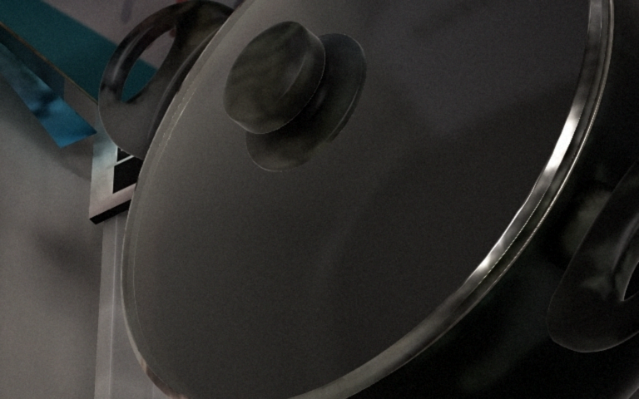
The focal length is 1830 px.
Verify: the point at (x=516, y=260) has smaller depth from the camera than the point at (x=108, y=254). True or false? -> true
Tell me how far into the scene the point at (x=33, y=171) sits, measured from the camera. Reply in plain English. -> By my estimate, the point at (x=33, y=171) is 969 mm from the camera.
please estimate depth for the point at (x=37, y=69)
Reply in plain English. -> The picture puts the point at (x=37, y=69) at a depth of 979 mm.
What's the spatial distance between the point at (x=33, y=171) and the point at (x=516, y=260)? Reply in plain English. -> Going straight from the point at (x=33, y=171) to the point at (x=516, y=260) covers 415 mm.
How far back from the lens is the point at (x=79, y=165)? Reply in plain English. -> Measured from the camera, the point at (x=79, y=165) is 1007 mm away.
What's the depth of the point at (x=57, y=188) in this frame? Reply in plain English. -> From the lens, the point at (x=57, y=188) is about 979 mm away.
